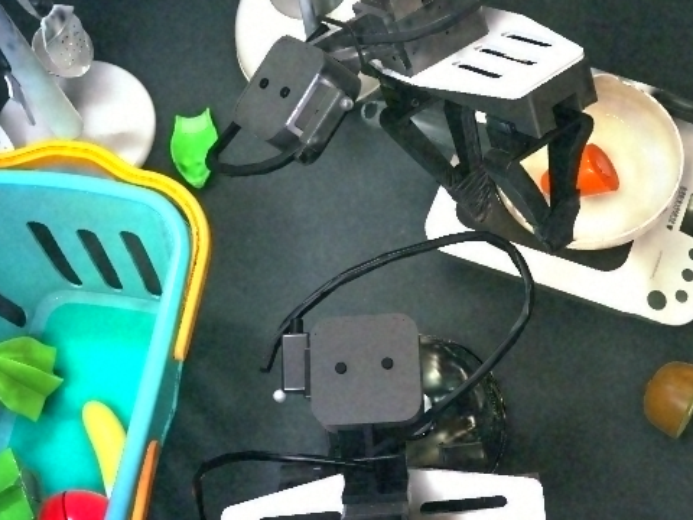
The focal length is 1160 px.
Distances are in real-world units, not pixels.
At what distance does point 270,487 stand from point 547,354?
0.637 feet

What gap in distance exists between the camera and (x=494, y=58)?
1.712 ft

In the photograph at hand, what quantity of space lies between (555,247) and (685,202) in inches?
7.26

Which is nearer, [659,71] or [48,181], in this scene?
[48,181]

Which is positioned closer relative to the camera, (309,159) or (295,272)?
(309,159)

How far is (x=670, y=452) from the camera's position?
70.0 cm

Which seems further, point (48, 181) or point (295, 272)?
point (295, 272)

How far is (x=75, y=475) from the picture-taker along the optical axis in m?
0.74

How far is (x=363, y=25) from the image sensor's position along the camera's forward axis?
0.53 meters

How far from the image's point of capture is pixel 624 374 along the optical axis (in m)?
0.72

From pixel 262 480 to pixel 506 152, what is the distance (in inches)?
11.84

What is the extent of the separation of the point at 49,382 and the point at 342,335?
30.4 centimetres

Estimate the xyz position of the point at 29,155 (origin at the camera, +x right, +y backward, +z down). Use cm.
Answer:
(-19.1, -69.9, -6.3)

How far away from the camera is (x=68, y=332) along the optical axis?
0.78 metres

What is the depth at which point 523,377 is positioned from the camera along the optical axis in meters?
0.73

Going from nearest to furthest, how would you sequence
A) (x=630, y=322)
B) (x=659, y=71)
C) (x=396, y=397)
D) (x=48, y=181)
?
1. (x=396, y=397)
2. (x=48, y=181)
3. (x=630, y=322)
4. (x=659, y=71)

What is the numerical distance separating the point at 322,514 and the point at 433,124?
281mm

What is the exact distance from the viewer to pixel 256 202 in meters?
0.81

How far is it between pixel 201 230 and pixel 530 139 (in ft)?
0.72

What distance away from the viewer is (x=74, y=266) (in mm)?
763

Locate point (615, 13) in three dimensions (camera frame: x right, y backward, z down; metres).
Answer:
(0.193, -0.826, -0.176)

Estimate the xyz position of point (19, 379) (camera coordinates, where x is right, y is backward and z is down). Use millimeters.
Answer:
(-206, -733, 75)

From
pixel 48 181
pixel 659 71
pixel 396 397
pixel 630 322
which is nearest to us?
pixel 396 397
